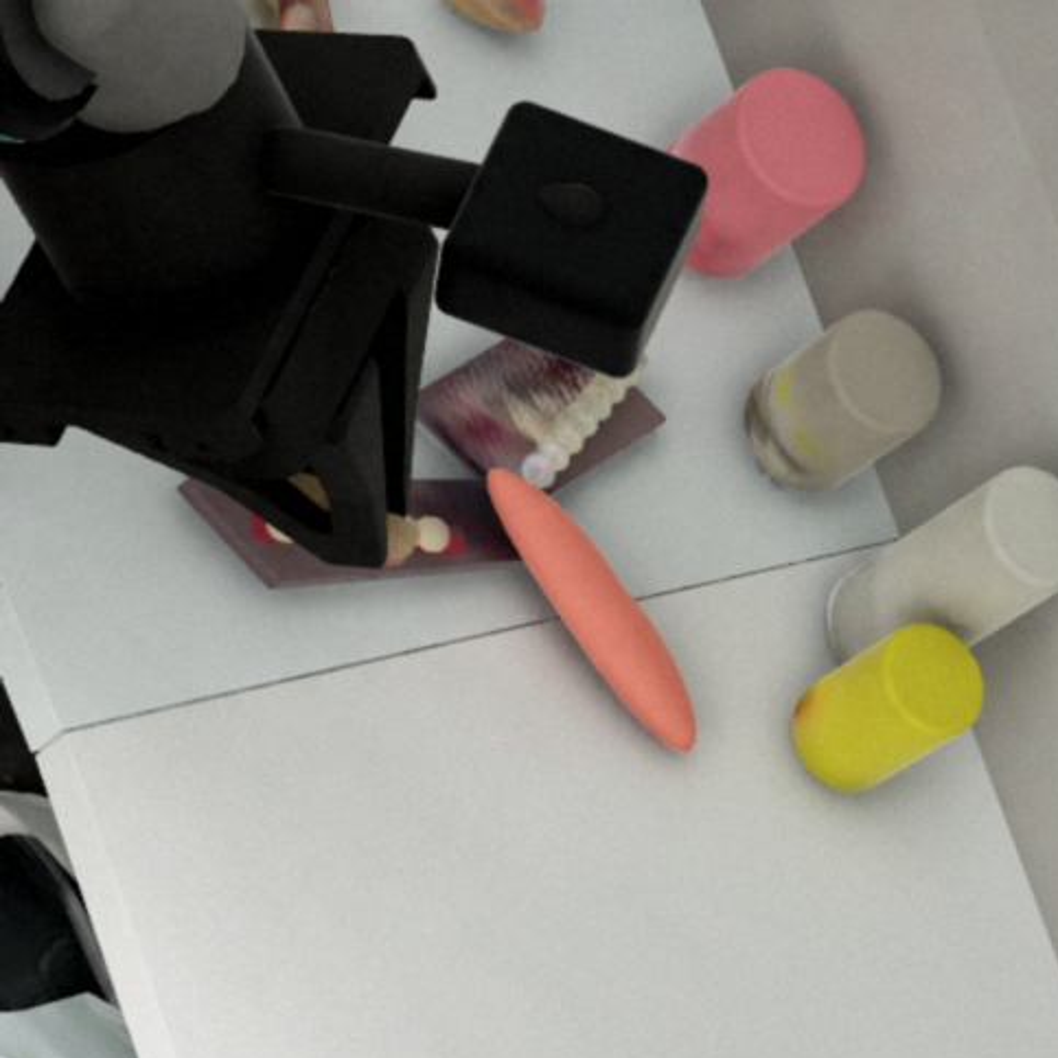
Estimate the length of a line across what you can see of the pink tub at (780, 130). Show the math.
True size ≈ 3.5 cm
Opposite edges: (711, 112), (801, 232)
Size in the image = √((801 − 711)² + (232 − 112)²) = 150 px
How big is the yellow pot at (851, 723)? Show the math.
True size ≈ 4.8 cm
Opposite edges: (802, 759), (972, 655)
Size in the image = √((972 − 802)² + (759 − 655)²) = 199 px
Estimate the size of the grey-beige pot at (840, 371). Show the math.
True size ≈ 4.9 cm
Opposite edges: (757, 459), (926, 343)
Size in the image = √((926 − 757)² + (459 − 343)²) = 205 px
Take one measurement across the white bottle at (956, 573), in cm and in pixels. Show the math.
True size ≈ 3.0 cm
Opposite edges: (924, 523), (994, 633)
Size in the image = √((994 − 924)² + (633 − 523)²) = 130 px
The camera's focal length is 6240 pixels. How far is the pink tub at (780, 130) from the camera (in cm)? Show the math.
Depth = focal length × true size / size in the image = 6240 × 3.5 / 150 = 145.6 cm
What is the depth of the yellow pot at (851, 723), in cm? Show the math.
Depth = focal length × true size / size in the image = 6240 × 4.8 / 199 = 150.5 cm
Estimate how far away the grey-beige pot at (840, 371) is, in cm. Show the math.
Depth = focal length × true size / size in the image = 6240 × 4.9 / 205 = 149.2 cm
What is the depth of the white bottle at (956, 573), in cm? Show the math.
Depth = focal length × true size / size in the image = 6240 × 3.0 / 130 = 144.0 cm
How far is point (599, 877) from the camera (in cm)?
141.4
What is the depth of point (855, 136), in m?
1.471
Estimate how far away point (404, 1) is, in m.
1.471
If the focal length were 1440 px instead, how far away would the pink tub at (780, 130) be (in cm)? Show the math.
Depth = focal length × true size / size in the image = 1440 × 3.5 / 150 = 33.6 cm
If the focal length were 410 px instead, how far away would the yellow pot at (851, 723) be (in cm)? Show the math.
Depth = focal length × true size / size in the image = 410 × 4.8 / 199 = 9.9 cm
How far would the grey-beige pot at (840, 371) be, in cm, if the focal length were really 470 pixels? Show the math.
Depth = focal length × true size / size in the image = 470 × 4.9 / 205 = 11.2 cm
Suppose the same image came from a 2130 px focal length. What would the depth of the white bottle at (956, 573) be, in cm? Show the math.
Depth = focal length × true size / size in the image = 2130 × 3.0 / 130 = 49.2 cm
